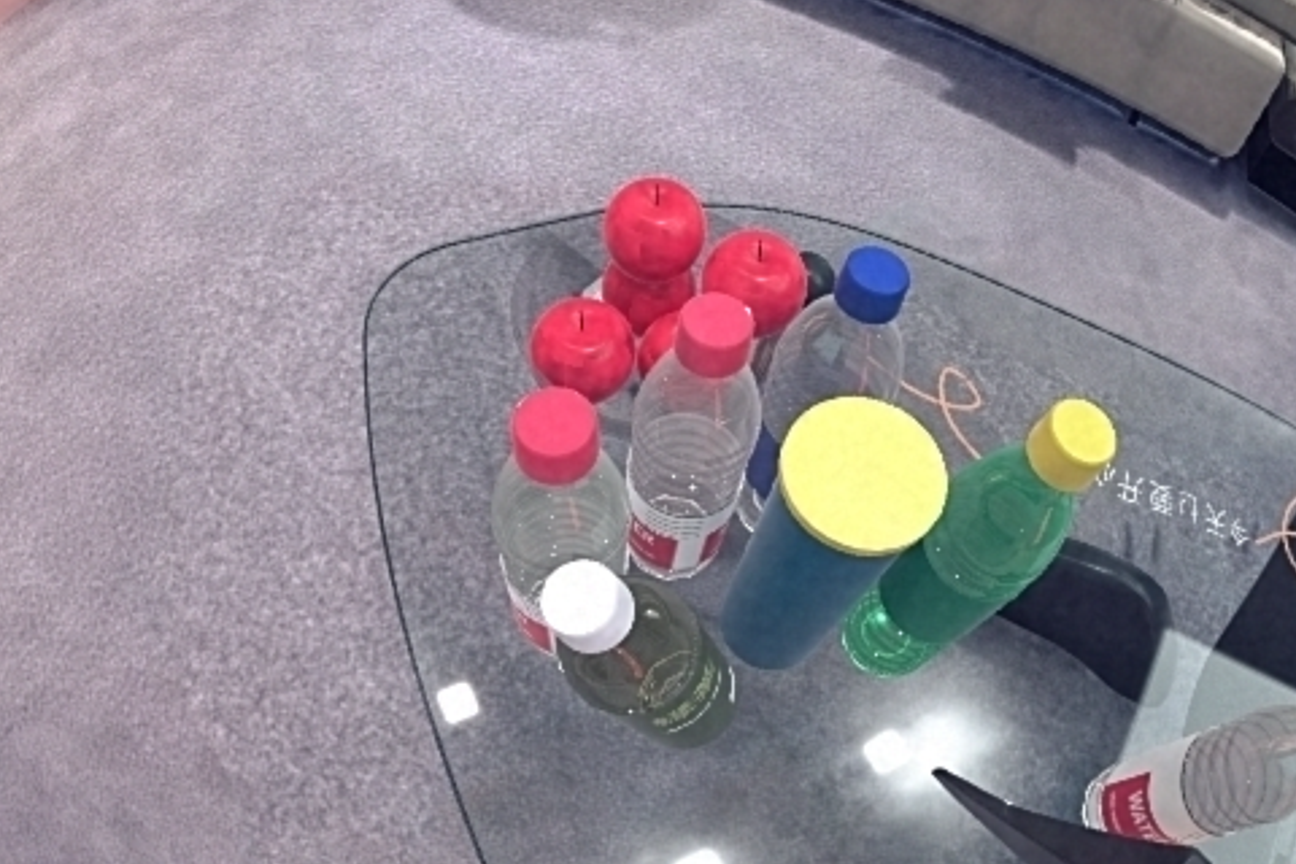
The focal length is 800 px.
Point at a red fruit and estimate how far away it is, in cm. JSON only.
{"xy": [592, 368], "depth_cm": 47.5}
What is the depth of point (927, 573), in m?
0.340
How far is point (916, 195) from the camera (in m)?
1.300
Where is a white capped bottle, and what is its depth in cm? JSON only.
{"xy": [662, 692], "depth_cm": 30.2}
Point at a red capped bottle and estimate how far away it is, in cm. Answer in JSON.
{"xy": [676, 517], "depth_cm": 39.8}
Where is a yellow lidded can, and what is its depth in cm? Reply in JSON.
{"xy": [773, 587], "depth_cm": 35.6}
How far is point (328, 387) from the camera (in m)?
0.987
